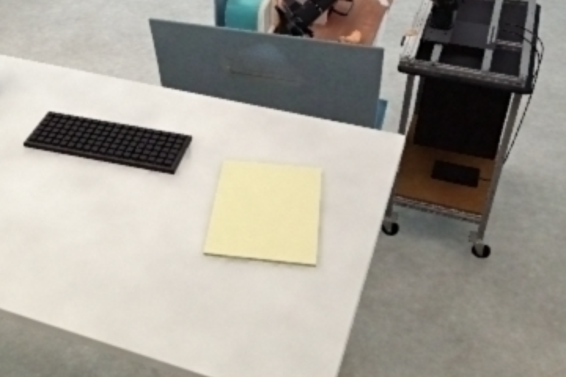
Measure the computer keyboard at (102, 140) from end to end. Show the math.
Real size ≈ 35.4 cm
Edges: (34, 129), (183, 155)
Size in the image = √((183 - 34)² + (155 - 129)²) = 151 px
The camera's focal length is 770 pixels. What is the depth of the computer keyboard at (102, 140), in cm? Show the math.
Depth = focal length × real size / size in the image = 770 × 35.4 / 151 = 180.5 cm
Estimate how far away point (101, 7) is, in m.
3.83
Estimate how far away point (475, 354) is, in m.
2.10
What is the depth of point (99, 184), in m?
1.63
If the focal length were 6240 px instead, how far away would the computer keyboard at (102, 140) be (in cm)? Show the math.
Depth = focal length × real size / size in the image = 6240 × 35.4 / 151 = 1462.9 cm
